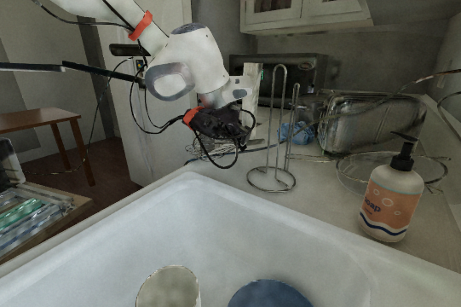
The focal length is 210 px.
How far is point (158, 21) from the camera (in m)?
1.151
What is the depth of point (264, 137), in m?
0.827
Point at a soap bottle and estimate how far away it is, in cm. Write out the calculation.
Location: (383, 205)
Opposite edges: (374, 237), (413, 143)
Size in pixels = sqrt((413 - 374)^2 + (237 - 143)^2) = 102 px
True size: about 16.6 cm
Depth = focal length * true size / size in pixels = 210 * 16.6 / 102 = 34.2 cm
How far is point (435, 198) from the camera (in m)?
0.454
